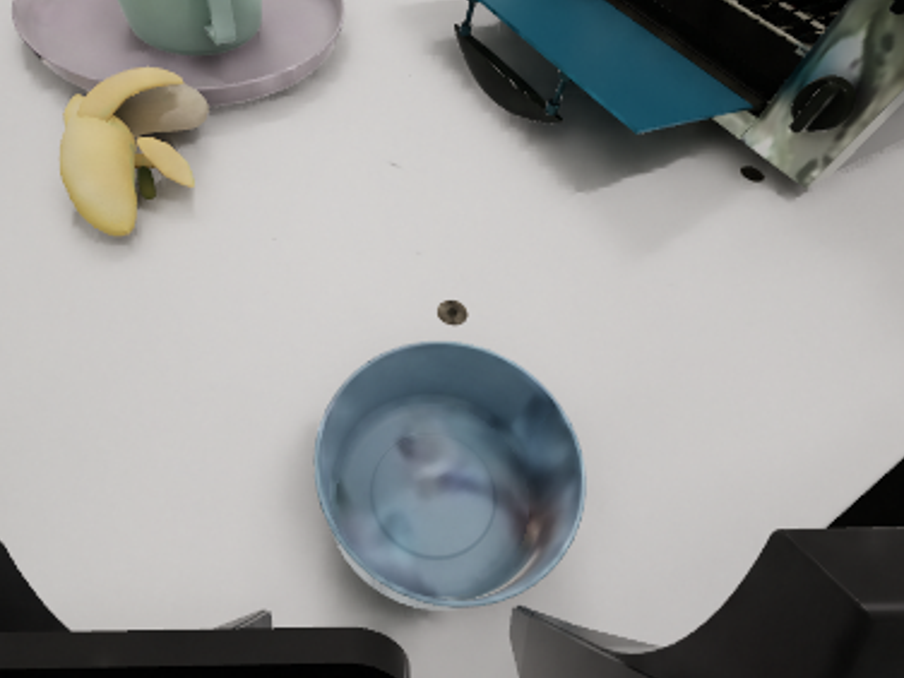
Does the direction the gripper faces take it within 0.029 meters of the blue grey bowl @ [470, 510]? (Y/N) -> N
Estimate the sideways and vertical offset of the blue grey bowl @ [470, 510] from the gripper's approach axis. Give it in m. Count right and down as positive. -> (0.038, 0.041)
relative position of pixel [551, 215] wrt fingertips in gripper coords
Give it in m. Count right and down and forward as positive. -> (0.119, -0.075, 0.277)
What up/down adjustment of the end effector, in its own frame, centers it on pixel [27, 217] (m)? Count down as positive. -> -0.080
